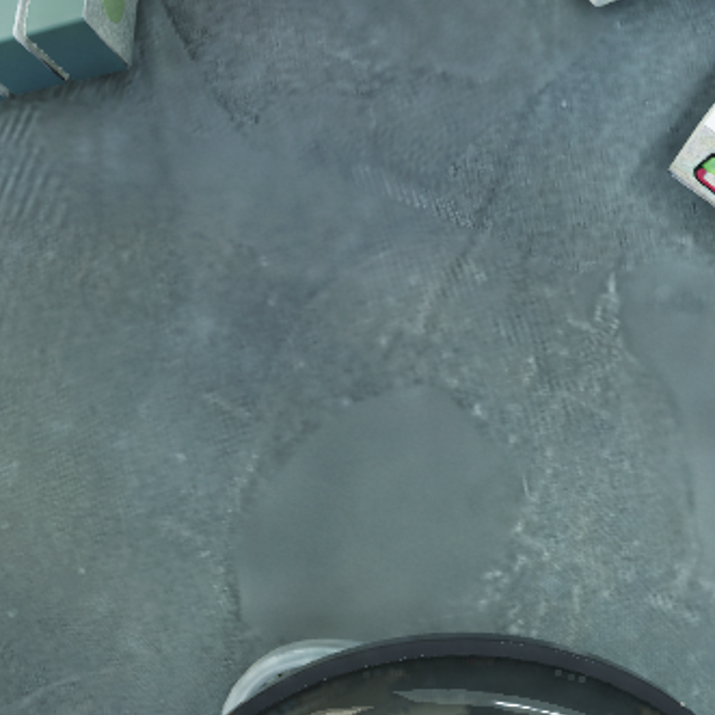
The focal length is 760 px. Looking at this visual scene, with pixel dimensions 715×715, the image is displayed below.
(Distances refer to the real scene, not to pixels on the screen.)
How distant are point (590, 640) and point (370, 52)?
18.4 centimetres

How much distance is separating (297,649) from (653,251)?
143 mm

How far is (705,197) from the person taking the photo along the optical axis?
0.658ft

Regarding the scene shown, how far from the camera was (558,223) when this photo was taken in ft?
0.678

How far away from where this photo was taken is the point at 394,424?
20.7 cm

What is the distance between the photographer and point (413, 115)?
216mm

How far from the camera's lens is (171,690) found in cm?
20.7

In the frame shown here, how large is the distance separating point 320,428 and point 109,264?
8.3 cm

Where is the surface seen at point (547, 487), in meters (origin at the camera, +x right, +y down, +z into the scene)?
(0.052, 0.035, 0.199)

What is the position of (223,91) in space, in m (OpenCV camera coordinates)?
(-0.042, -0.083, 0.225)

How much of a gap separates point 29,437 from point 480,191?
15.4 cm

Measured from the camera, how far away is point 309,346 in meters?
0.212

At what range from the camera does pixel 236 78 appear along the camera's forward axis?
0.225m

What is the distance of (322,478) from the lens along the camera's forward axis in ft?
0.681

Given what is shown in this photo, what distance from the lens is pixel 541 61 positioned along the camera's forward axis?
0.213m

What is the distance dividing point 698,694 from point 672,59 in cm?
19.2

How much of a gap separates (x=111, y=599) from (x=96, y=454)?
1.72 inches

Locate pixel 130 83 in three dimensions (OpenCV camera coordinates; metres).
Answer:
(-0.074, -0.090, 0.230)
